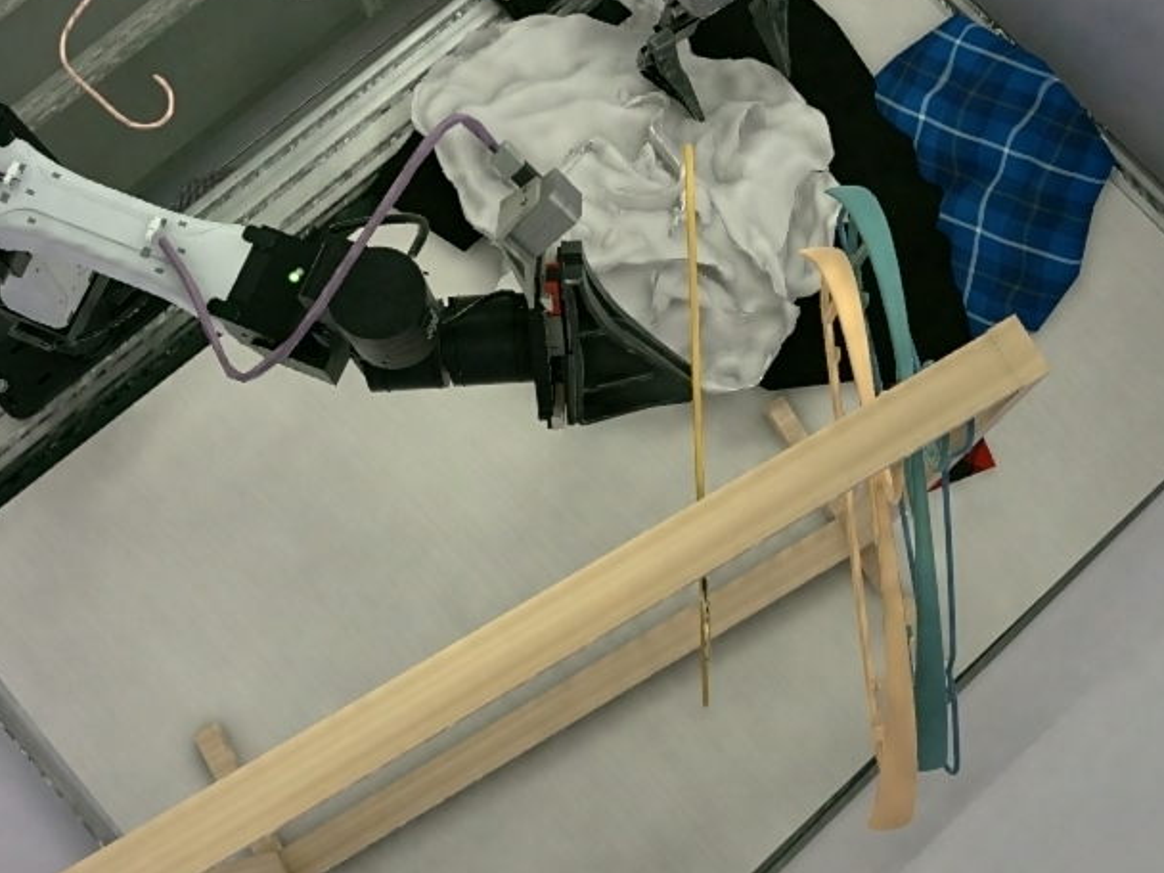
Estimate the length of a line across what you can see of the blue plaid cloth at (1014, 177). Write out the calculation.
True span: about 30.8 cm
Endpoints: (949, 19), (1063, 296)
Apparent span = sqrt((1063 - 949)^2 + (296 - 19)^2) = 300 px
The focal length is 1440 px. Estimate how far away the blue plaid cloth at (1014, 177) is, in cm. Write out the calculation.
Distance = focal length * true span / apparent span = 1440 * 30.8 / 300 = 147.8 cm
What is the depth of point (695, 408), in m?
0.842
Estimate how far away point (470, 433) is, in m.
1.360
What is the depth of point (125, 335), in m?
1.336
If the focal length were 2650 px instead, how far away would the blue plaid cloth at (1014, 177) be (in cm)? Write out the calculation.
Distance = focal length * true span / apparent span = 2650 * 30.8 / 300 = 272.1 cm
